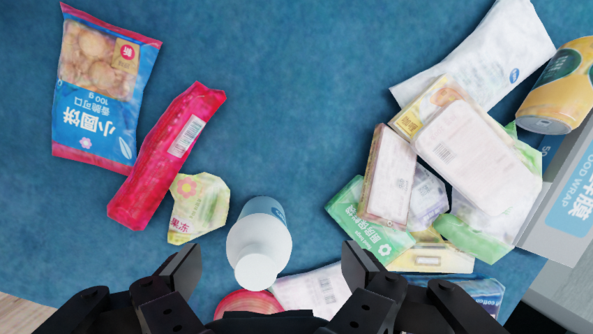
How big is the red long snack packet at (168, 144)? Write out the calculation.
Actual size ≈ 21.1 cm
Edge pixels: (119, 222), (205, 86)
Size in pixels = √((205 - 119)² + (222 - 86)²) = 161 px
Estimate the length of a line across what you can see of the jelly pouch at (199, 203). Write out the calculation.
Actual size ≈ 9.4 cm
Edge pixels: (198, 236), (200, 173)
Size in pixels = √((200 - 198)² + (236 - 173)²) = 63 px
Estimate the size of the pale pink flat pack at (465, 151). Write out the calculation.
Actual size ≈ 14.7 cm
Edge pixels: (431, 117), (515, 201)
Size in pixels = √((515 - 431)² + (201 - 117)²) = 119 px
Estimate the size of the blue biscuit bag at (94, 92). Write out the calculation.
Actual size ≈ 17.6 cm
Edge pixels: (80, 161), (110, 24)
Size in pixels = √((110 - 80)² + (161 - 24)²) = 140 px
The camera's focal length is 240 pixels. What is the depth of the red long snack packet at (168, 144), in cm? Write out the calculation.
Distance from the camera = focal length · actual size / size in pixels = 240 · 21.1 / 161 = 31.5 cm
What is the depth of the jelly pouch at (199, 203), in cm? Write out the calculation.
Distance from the camera = focal length · actual size / size in pixels = 240 · 9.4 / 63 = 35.8 cm
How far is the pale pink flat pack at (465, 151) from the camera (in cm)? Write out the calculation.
Distance from the camera = focal length · actual size / size in pixels = 240 · 14.7 / 119 = 29.6 cm
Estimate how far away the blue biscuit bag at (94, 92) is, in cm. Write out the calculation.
Distance from the camera = focal length · actual size / size in pixels = 240 · 17.6 / 140 = 30.2 cm
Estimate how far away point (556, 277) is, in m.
1.246
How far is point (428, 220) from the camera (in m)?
0.339
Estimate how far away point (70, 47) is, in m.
0.282
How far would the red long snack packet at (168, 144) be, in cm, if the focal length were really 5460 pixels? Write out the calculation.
Distance from the camera = focal length · actual size / size in pixels = 5460 · 21.1 / 161 = 715.6 cm
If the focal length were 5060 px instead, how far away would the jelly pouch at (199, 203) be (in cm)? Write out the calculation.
Distance from the camera = focal length · actual size / size in pixels = 5060 · 9.4 / 63 = 755.0 cm
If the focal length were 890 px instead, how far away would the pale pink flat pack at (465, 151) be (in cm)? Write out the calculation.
Distance from the camera = focal length · actual size / size in pixels = 890 · 14.7 / 119 = 109.9 cm
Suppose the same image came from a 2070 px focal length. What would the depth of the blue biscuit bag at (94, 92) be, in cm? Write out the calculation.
Distance from the camera = focal length · actual size / size in pixels = 2070 · 17.6 / 140 = 260.2 cm
